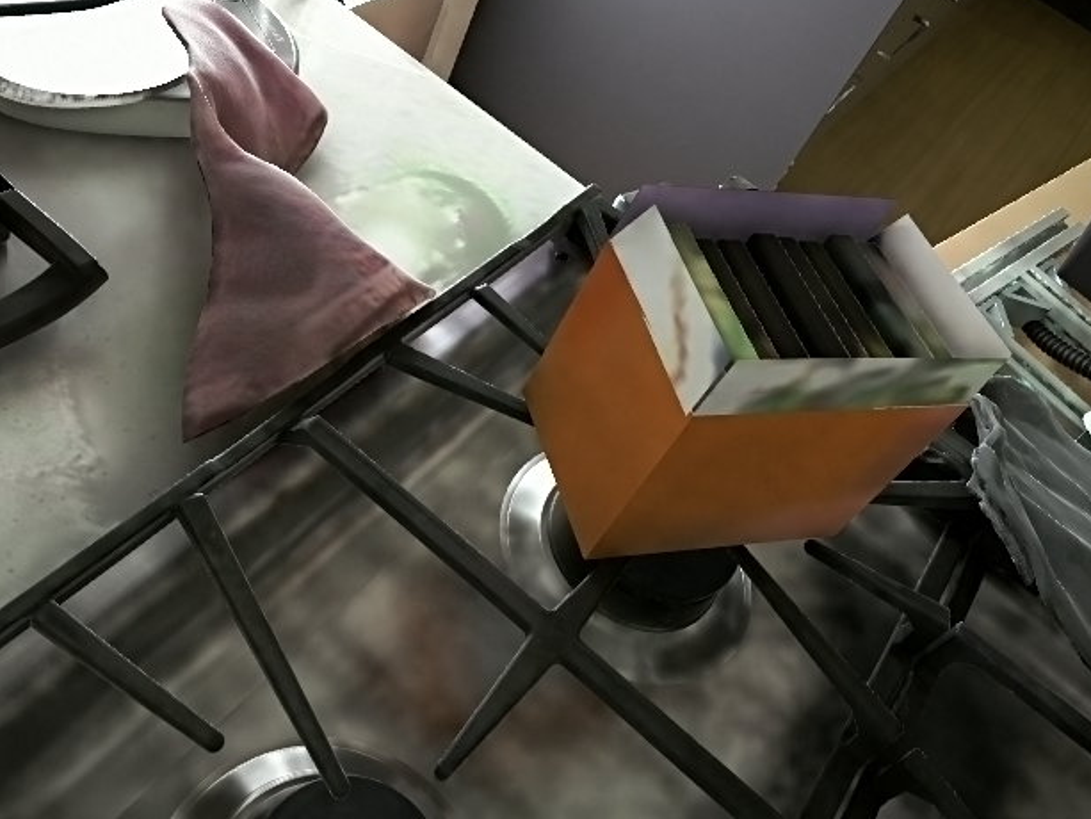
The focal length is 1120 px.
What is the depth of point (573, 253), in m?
0.665
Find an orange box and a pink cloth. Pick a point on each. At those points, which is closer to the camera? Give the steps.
Orange box: pixel (812, 413), depth: about 42.3 cm
Pink cloth: pixel (262, 335), depth: about 48.7 cm
Compare the depths: 42.3 < 48.7
Closer: orange box
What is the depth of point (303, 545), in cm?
50.7
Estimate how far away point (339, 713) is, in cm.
46.9
